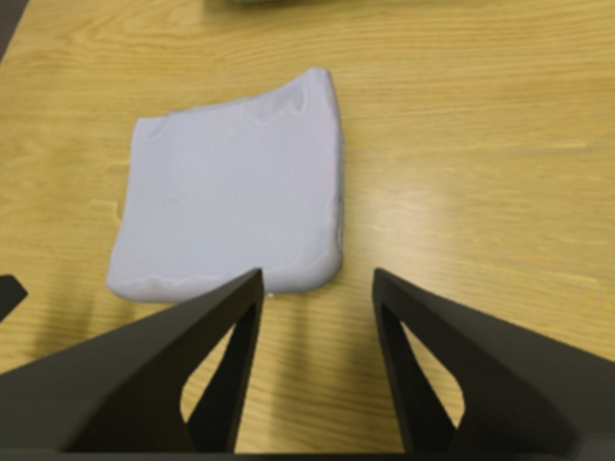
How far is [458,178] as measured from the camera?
0.587 ft

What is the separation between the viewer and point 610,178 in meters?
0.154

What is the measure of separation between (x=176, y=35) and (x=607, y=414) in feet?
1.331

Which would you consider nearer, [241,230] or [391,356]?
[391,356]

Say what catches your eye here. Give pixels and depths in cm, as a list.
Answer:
- light grey folded towel [222,168]: 20.0 cm

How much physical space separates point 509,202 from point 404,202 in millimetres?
66

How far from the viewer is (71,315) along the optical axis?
24.5cm

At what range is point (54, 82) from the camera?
1.115 feet

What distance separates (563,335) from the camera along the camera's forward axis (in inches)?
5.65

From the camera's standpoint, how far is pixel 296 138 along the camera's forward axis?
180 millimetres

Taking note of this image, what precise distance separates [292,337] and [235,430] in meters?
0.113

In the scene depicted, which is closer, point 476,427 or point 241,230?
point 476,427

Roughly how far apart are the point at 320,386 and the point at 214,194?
0.513 ft

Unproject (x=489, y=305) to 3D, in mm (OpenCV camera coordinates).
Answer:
(114, 47, 157)

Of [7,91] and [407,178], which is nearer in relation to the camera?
[407,178]

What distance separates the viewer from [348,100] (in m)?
0.217

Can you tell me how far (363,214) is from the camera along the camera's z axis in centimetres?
19.2

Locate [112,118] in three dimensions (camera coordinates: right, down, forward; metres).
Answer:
(-0.216, -0.124, 0.294)
